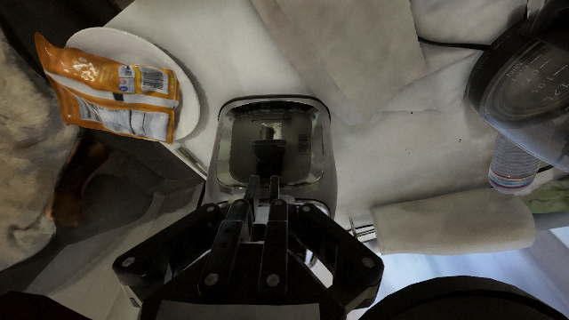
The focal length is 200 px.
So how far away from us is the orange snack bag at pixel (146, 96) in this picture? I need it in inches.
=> 11.5
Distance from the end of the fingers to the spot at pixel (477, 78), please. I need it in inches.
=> 12.3
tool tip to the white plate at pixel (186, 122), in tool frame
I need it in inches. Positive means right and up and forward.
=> [-5.7, +0.4, +6.8]
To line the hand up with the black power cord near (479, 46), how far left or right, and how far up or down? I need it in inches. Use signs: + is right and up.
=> [+10.5, +4.7]
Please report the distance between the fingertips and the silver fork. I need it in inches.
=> 10.8
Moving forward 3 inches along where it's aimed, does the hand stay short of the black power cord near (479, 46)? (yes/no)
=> Yes
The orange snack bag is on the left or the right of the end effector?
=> left
